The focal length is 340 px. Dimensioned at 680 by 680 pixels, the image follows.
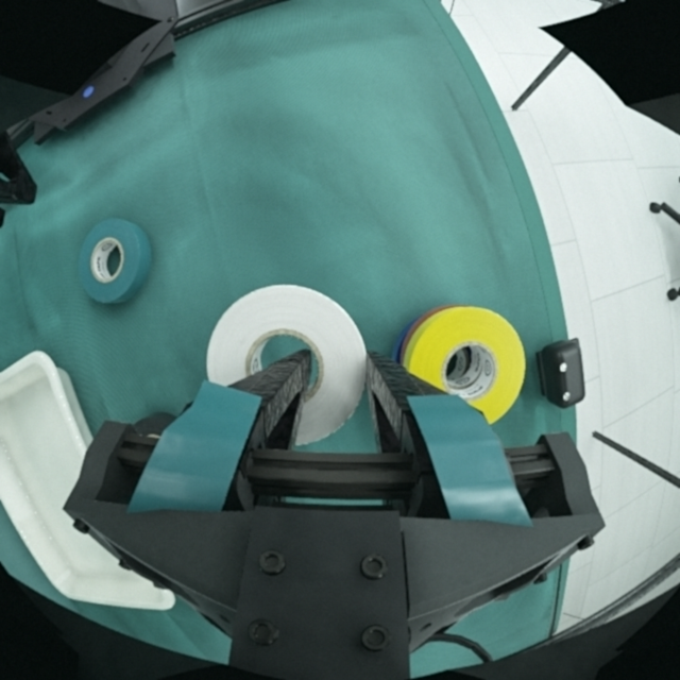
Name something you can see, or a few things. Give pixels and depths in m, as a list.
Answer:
- teal tape [105, 235]: 0.228 m
- white tape [337, 395]: 0.157 m

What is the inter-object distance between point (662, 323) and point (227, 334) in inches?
63.72

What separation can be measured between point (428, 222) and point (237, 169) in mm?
157

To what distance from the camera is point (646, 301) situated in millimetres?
962

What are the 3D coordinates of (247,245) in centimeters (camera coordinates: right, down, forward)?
(-7.1, -7.2, 24.9)

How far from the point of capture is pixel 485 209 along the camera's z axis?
0.796ft

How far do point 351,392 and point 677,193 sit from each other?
1842 millimetres

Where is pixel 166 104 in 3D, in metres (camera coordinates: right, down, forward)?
(-0.161, -0.218, 0.234)

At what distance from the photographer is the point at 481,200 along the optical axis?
0.242 meters

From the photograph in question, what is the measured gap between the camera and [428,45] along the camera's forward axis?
225 mm

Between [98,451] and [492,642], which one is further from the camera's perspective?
[492,642]

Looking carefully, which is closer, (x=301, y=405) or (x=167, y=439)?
(x=167, y=439)

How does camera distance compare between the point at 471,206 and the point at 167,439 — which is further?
the point at 471,206

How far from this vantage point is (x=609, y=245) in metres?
0.945

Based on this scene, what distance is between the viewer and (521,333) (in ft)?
0.829

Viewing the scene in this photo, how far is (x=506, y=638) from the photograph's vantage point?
29.5cm

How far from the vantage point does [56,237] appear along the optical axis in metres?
0.248

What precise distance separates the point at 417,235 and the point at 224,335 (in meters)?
0.164
